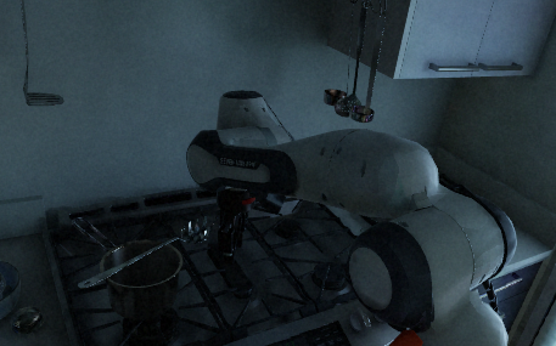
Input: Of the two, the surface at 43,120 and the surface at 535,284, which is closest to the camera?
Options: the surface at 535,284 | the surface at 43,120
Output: the surface at 43,120
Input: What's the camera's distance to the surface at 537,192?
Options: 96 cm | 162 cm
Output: 162 cm
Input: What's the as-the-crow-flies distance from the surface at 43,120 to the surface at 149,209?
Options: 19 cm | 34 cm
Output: 34 cm
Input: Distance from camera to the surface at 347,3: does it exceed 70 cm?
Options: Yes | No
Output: Yes
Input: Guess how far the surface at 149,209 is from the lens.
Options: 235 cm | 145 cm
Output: 145 cm
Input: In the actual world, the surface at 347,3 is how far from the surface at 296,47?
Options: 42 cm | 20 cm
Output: 20 cm
